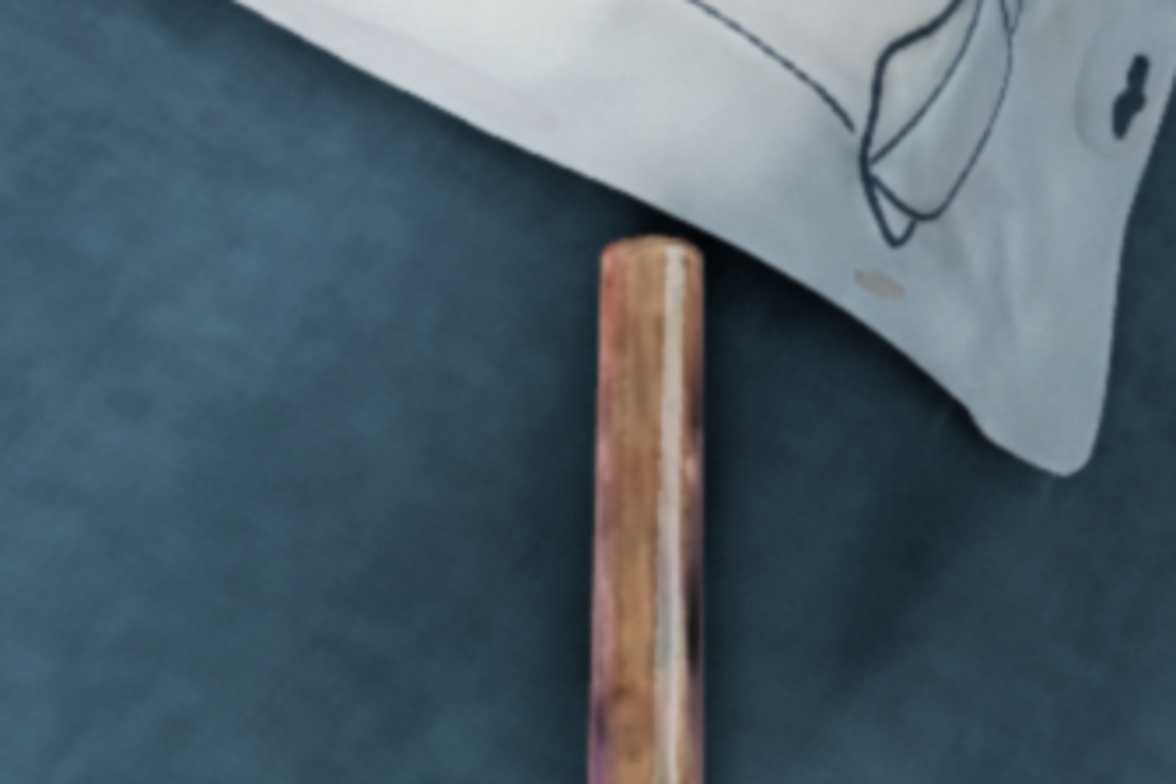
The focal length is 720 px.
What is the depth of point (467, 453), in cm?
17.1
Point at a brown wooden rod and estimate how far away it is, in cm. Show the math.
Position in the image: (631, 771)
Endpoints: (591, 710), (702, 710)
Apparent size = 702 − 591 = 111 px
Actual size ≈ 2.3 cm
Distance from the camera = focal length × actual size / apparent size = 720 × 2.3 / 111 = 14.9 cm
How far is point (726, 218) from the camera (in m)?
0.170
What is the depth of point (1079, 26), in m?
0.202
